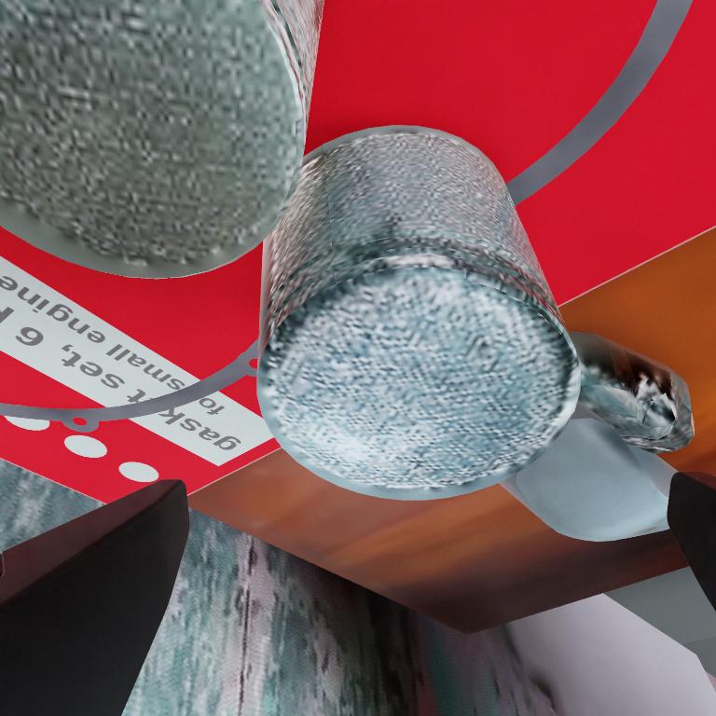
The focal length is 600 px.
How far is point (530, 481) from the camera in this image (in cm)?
18.9

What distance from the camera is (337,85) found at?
13.2cm

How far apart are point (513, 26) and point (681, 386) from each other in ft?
0.456

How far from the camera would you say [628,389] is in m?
0.184

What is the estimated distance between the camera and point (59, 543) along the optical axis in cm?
7.6

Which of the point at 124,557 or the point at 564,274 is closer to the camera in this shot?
the point at 124,557

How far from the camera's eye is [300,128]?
8.3 cm

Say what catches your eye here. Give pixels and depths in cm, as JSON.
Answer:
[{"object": "silver piston", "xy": [408, 312], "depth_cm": 10.2}]

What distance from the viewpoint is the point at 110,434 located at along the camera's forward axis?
0.726 feet

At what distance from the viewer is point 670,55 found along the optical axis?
129 millimetres

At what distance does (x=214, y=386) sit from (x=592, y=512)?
0.429ft

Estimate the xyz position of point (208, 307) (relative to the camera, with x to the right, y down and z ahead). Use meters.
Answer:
(-0.044, -0.015, 0.178)

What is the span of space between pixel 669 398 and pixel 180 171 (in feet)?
0.551

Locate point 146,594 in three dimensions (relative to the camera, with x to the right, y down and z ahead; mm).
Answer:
(-31, 35, 89)

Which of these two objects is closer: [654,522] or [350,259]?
[350,259]

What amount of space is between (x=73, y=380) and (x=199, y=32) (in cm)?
15.6

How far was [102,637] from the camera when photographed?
78mm

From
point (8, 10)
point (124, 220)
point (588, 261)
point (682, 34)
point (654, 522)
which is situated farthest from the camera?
point (654, 522)
